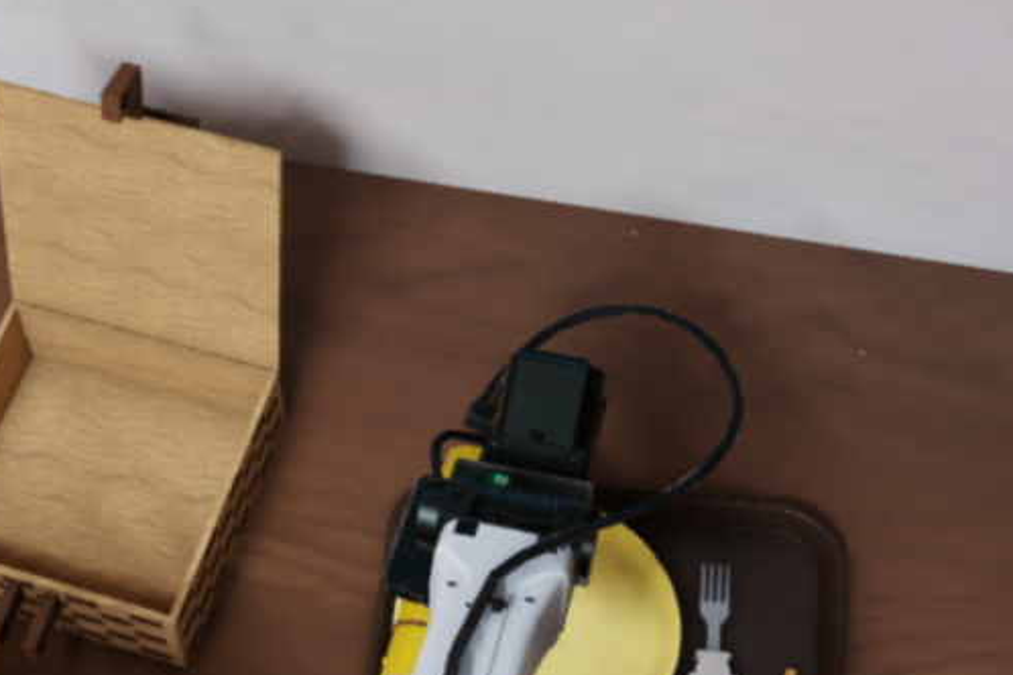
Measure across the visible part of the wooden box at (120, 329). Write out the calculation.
Actual span: about 34.3 cm
Edge pixels: (58, 628), (166, 112)
Span in the image = sqrt((166 - 58)^2 + (628 - 112)^2) = 527 px
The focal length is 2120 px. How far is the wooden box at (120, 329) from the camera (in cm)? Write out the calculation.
Distance from the camera = focal length * actual span / span in the image = 2120 * 34.3 / 527 = 138.0 cm
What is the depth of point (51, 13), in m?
1.50
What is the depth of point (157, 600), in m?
1.40
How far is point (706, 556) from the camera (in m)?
1.40
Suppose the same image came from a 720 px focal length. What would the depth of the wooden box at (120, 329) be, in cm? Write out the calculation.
Distance from the camera = focal length * actual span / span in the image = 720 * 34.3 / 527 = 46.9 cm
